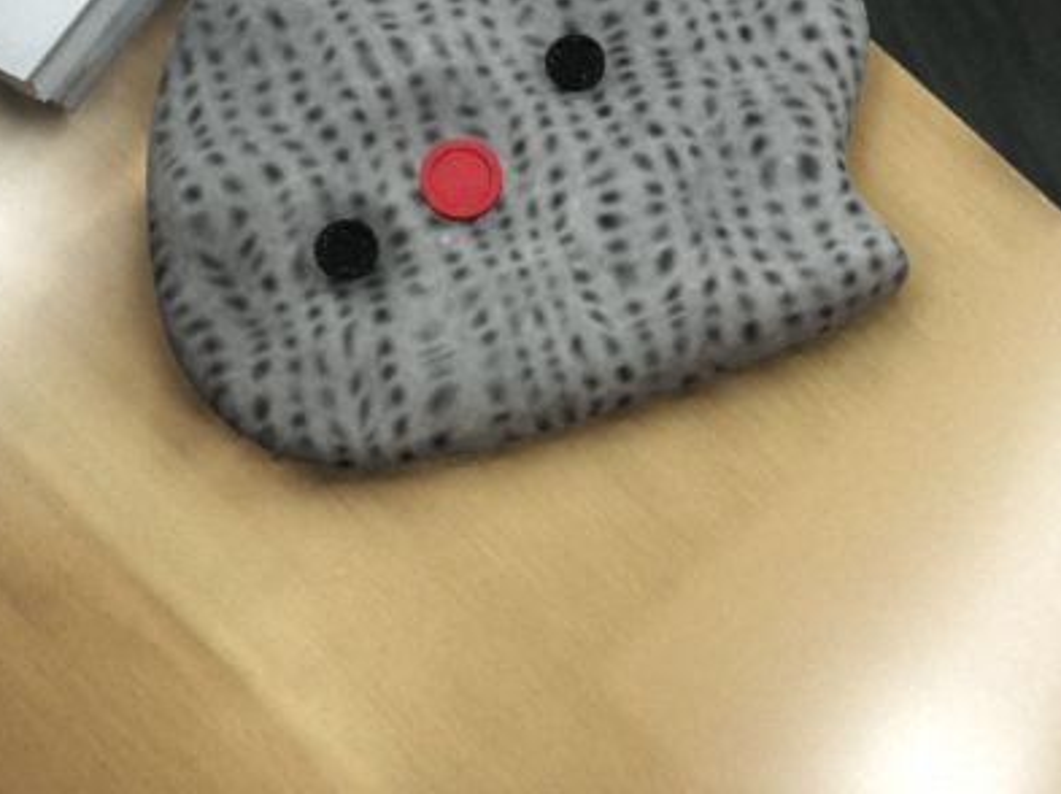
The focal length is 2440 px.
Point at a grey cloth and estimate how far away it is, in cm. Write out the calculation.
Pixel: (503, 241)
Endpoints: (146, 179), (869, 52)
Size in pixels = √((869 − 146)² + (179 − 52)²) = 734 px
True size ≈ 18.3 cm
Distance = focal length × true size / size in pixels = 2440 × 18.3 / 734 = 60.8 cm
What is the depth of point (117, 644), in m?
0.576
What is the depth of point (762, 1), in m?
0.620
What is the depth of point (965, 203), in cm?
63.2
